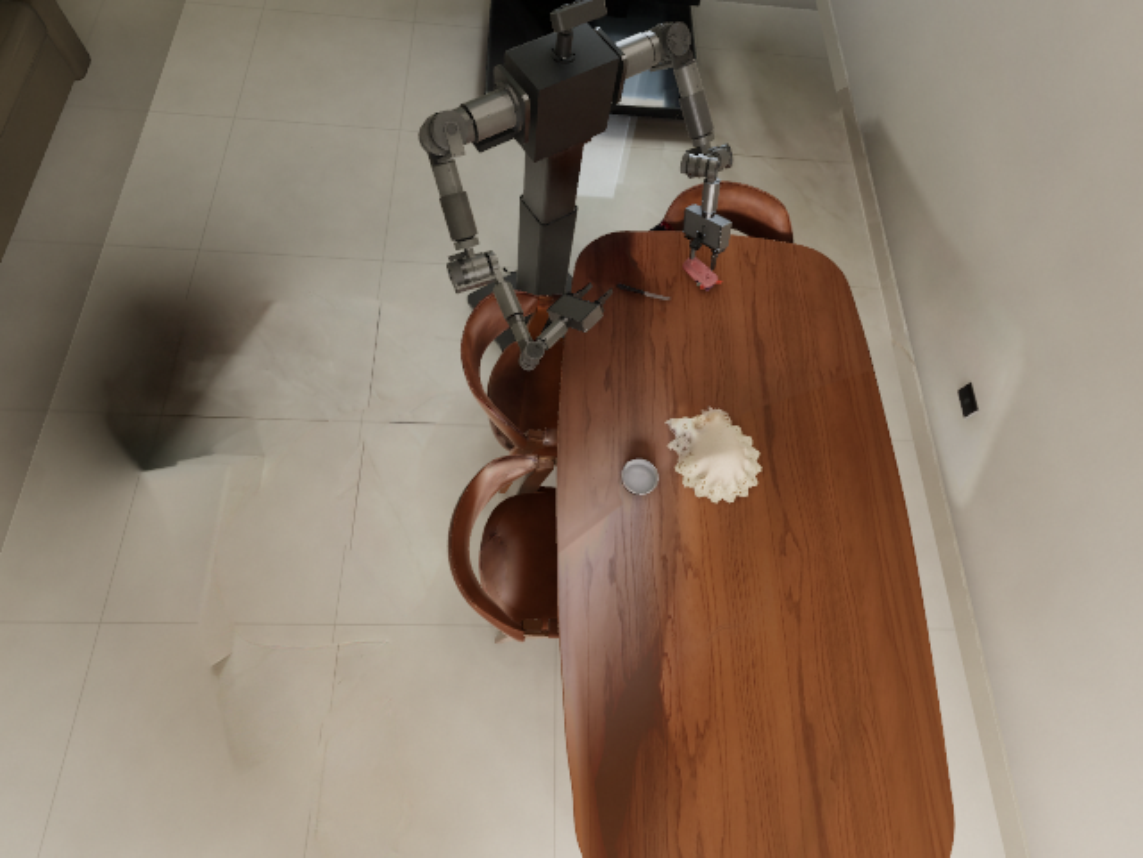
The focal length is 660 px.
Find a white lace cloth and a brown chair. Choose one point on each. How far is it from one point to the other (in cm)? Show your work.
White lace cloth: pixel (729, 465), depth ≈ 196.1 cm
Brown chair: pixel (504, 597), depth ≈ 208.6 cm
Difference across the image ≈ 79.7 cm
Depth difference = 208.6 - 196.1 = 12.5 cm
Straight-line distance = √(difference across the image² + depth difference²) = √(79.7² + 12.5²) = 80.7 cm
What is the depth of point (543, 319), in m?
2.368
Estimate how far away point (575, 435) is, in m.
2.036
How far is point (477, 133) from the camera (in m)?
1.820
